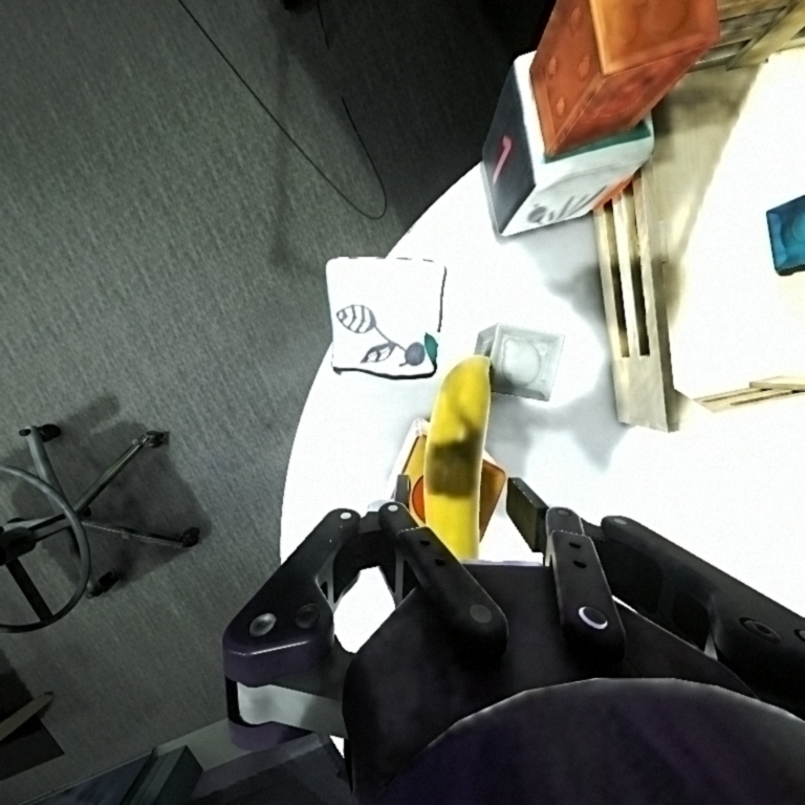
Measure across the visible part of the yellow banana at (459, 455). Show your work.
Physical size ~ 3.6 cm
Edges: (425, 453), (483, 457)
Size in pixels = sqrt((483 - 425)**2 + (457 - 453)**2) = 58 px
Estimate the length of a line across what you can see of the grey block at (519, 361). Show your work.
Physical size ~ 7.6 cm
Edges: (473, 353), (557, 368)
Size in pixels = sqrt((557 - 473)**2 + (368 - 353)**2) = 85 px
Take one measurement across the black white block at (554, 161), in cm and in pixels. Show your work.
Physical size ~ 10.9 cm
Edges: (490, 128), (617, 193)
Size in pixels = sqrt((617 - 490)**2 + (193 - 128)**2) = 143 px
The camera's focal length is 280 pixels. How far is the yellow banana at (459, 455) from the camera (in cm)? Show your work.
Distance from the camera = focal length * physical size / size in pixels = 280 * 3.6 / 58 = 17.4 cm
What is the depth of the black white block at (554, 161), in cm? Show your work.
Distance from the camera = focal length * physical size / size in pixels = 280 * 10.9 / 143 = 21.3 cm
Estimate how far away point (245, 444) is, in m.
1.05
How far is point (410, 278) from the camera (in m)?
0.19
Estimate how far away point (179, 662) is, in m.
1.17
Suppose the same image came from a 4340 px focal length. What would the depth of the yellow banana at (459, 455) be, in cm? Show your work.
Distance from the camera = focal length * physical size / size in pixels = 4340 * 3.6 / 58 = 269.4 cm
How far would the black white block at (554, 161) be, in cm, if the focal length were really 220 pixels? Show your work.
Distance from the camera = focal length * physical size / size in pixels = 220 * 10.9 / 143 = 16.8 cm
